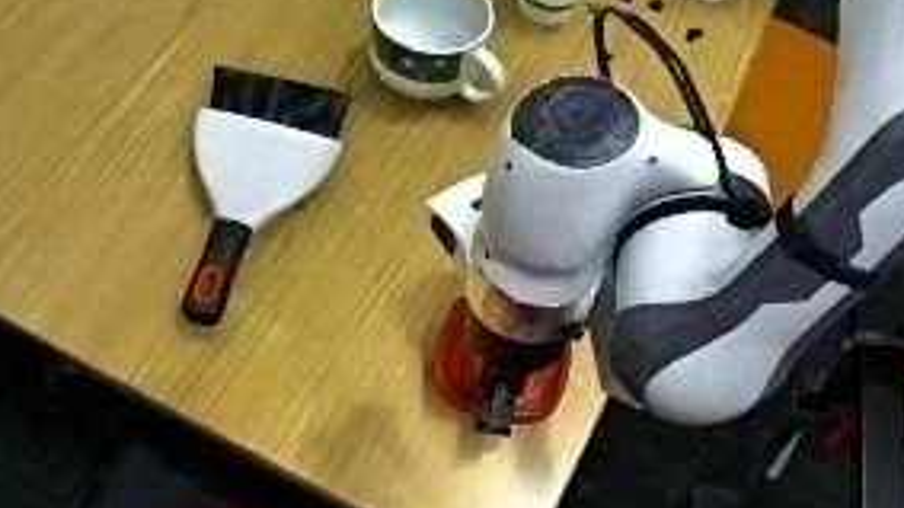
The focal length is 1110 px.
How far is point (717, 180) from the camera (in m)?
0.61
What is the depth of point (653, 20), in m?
1.20
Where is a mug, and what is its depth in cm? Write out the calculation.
Location: (445, 33)
Edges: (371, 35), (487, 35)
Apparent size = 487 − 371 = 116 px
Real size ≈ 11.2 cm
Depth = focal length × real size ÷ apparent size = 1110 × 11.2 ÷ 116 = 107.2 cm
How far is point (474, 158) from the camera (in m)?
1.08
